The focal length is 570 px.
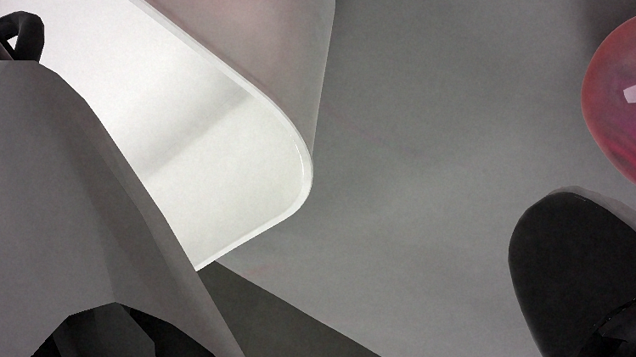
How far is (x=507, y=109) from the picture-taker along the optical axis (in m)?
0.265

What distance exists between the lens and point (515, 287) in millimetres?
115

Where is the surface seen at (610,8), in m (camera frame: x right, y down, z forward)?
(0.111, -0.064, 0.214)

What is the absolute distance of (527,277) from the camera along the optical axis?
0.359ft

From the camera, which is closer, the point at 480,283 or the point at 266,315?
the point at 480,283

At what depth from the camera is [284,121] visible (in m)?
0.165

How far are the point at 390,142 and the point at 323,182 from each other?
5.9 cm

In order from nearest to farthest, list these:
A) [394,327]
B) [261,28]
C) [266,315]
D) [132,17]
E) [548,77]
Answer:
[261,28] < [548,77] < [132,17] < [394,327] < [266,315]

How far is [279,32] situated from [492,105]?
0.423 feet

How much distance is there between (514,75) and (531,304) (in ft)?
0.538

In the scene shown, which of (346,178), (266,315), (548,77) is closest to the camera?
(548,77)

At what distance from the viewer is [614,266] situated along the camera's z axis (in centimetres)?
9.4

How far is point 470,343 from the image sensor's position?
0.474 meters

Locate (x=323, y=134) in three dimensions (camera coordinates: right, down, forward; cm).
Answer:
(0.3, -2.4, 31.0)

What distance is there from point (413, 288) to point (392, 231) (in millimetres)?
75

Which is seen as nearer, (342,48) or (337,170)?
(342,48)

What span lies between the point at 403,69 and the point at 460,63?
2.6 cm

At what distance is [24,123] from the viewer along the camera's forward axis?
0.024 m

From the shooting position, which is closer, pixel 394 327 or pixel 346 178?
pixel 346 178

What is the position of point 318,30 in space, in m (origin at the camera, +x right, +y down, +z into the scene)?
(0.000, -0.053, 0.201)

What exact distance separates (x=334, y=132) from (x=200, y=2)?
0.156 metres

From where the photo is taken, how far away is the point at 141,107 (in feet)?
1.065

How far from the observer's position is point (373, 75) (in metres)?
0.268
